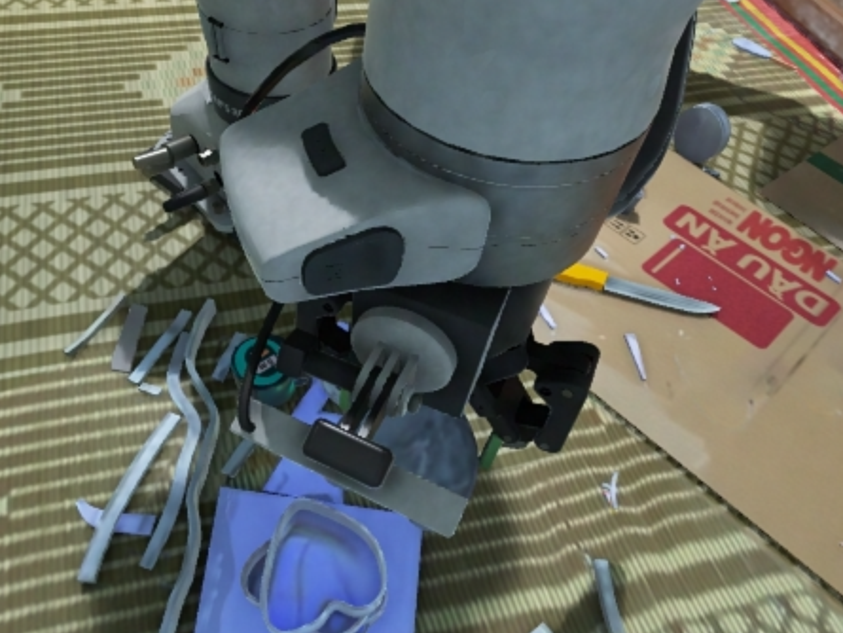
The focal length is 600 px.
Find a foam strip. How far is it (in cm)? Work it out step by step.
Pixel: (89, 560)
Edges: (81, 581), (170, 411)
Span in pixels = sqrt((170 - 81)^2 + (581 - 411)^2) = 192 px
Real span ≈ 15.0 cm
Distance = focal length * real span / span in pixels = 600 * 15.0 / 192 = 46.9 cm
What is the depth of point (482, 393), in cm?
28.5
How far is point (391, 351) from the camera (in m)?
0.21
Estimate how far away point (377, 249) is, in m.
0.18
